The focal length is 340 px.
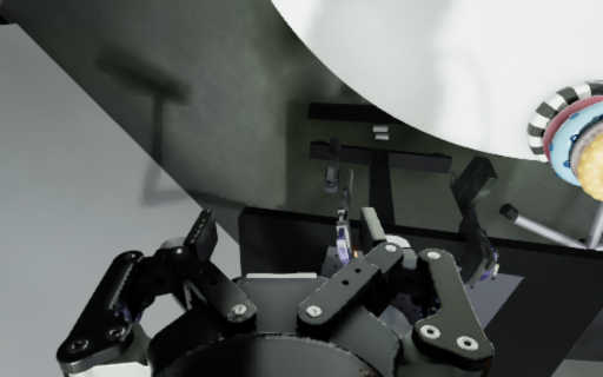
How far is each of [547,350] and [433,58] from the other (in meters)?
0.560

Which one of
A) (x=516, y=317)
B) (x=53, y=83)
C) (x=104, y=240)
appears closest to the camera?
(x=516, y=317)

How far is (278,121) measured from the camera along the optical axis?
1.553m

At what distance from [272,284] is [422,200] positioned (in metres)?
1.610

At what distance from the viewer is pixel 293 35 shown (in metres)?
1.356

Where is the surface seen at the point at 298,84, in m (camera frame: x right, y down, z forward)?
(-0.013, -0.448, 1.450)

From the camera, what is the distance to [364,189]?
1.653 metres

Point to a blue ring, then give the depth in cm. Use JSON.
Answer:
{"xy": [557, 145], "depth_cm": 35.9}

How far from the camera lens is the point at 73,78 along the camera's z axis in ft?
5.322

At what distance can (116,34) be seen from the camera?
1.479m

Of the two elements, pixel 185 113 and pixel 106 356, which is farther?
pixel 185 113

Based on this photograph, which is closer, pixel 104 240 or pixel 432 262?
pixel 432 262

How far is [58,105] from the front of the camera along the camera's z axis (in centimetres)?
149.4

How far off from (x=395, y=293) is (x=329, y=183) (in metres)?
0.435

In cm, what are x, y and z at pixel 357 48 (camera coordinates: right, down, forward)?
(6.8, -17.0, 41.0)

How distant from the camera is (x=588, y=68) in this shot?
0.380 metres

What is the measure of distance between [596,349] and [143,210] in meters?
1.909

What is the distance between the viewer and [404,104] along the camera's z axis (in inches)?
17.08
